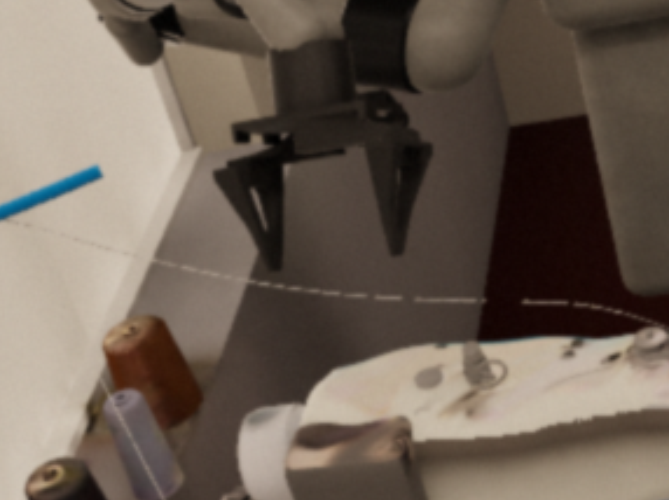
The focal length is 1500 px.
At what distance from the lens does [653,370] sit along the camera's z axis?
1.03 metres

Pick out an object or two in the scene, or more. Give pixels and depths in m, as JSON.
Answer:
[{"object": "lilac thread spool", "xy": [143, 438], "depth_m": 1.410}, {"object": "brown thread cone", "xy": [134, 344], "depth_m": 1.508}]

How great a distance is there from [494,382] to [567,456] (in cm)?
7.4

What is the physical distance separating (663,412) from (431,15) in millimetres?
387

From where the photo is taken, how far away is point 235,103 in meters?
2.06

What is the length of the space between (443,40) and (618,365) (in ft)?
1.03

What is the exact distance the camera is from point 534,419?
3.401 feet

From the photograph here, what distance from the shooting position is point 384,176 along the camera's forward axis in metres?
0.96

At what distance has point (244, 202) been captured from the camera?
3.324ft

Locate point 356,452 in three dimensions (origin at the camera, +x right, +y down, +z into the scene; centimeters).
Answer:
(1.6, 14.2, 105.4)

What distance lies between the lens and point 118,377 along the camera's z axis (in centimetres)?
152.5

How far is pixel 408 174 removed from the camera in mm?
1006

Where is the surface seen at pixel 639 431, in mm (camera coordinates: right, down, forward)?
(207, 123, 1018)

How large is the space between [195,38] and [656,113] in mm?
402

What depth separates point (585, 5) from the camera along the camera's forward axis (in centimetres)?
123.7
